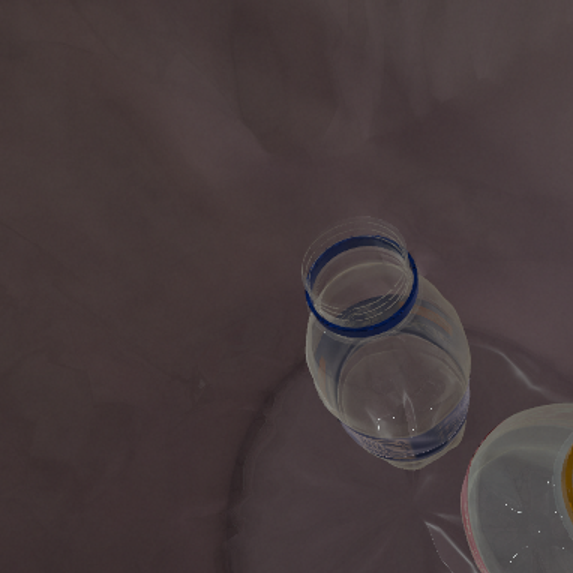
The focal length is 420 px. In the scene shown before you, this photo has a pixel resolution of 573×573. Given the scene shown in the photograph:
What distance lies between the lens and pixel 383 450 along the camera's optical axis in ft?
0.53

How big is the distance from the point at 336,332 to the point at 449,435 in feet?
0.28

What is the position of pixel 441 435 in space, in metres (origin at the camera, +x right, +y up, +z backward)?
(0.061, -0.056, -0.152)

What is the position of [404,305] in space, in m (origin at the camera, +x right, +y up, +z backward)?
(0.031, -0.005, -0.101)

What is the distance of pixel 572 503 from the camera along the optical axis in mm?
69

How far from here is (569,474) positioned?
7.2 centimetres

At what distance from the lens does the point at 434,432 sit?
144 mm

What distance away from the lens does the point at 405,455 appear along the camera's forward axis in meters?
0.16

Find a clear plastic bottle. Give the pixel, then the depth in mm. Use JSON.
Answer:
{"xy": [408, 414], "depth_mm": 125}

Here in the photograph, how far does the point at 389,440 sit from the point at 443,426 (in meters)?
0.02

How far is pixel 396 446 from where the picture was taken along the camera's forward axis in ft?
0.50

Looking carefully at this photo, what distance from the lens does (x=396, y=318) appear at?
0.332 ft

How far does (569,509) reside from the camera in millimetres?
70
